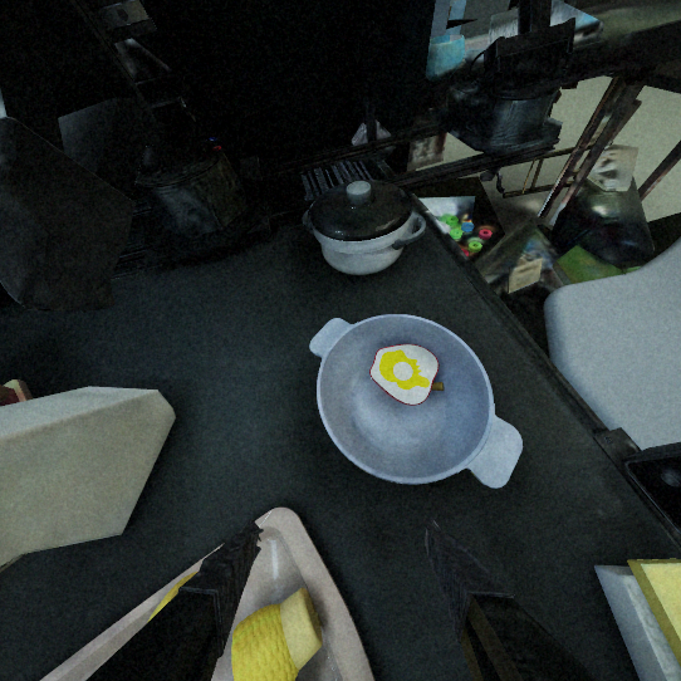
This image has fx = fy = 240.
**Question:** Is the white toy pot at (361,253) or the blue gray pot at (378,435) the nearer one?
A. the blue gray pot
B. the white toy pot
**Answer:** A. the blue gray pot

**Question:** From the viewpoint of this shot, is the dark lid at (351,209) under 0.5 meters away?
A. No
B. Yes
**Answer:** B. Yes

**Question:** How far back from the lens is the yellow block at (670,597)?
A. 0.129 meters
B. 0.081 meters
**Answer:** A. 0.129 meters

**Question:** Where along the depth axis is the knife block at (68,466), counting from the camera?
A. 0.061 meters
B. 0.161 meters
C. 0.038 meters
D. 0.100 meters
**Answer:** B. 0.161 meters

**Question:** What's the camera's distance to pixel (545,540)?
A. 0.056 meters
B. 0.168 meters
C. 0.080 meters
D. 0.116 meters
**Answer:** B. 0.168 meters

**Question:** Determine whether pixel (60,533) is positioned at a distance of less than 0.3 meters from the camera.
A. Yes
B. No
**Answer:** A. Yes

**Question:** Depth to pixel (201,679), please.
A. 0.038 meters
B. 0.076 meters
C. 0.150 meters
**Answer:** B. 0.076 meters

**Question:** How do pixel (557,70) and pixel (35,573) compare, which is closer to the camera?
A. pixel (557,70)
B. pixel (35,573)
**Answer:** B. pixel (35,573)

